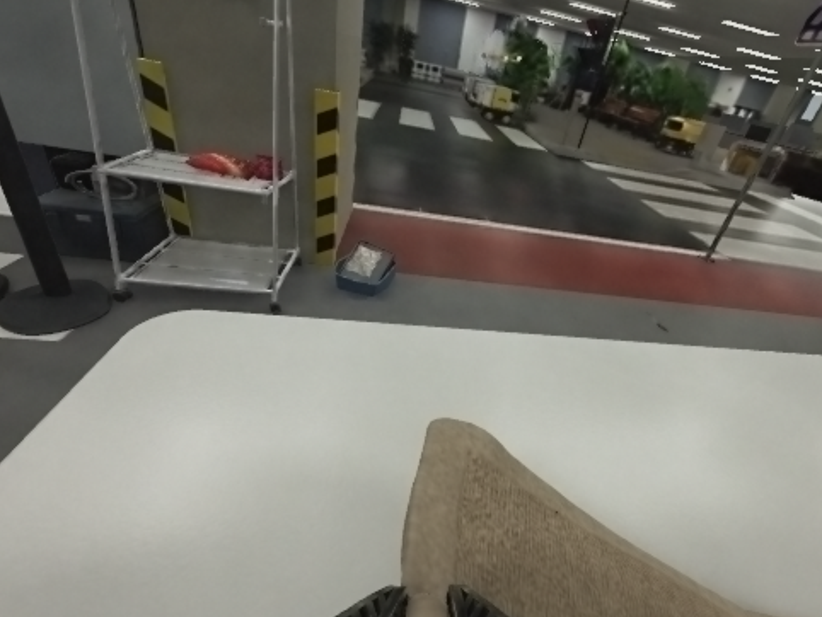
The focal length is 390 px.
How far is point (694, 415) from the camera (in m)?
0.329
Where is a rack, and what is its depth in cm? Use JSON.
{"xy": [227, 256], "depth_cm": 170.0}
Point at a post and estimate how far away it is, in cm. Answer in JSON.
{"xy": [58, 292], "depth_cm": 134.1}
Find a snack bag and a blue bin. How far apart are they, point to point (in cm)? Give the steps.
Snack bag: at (219, 161), depth ≈ 144.9 cm
Blue bin: at (372, 278), depth ≈ 182.4 cm
Difference in the image plane ≈ 64.5 cm
Depth difference = 182.4 - 144.9 = 37.5 cm
Distance = sqrt(difference in the image plane^2 + depth difference^2) = sqrt(64.5^2 + 37.5^2) = 74.6 cm
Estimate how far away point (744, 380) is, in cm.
38.5
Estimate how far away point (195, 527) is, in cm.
19.0
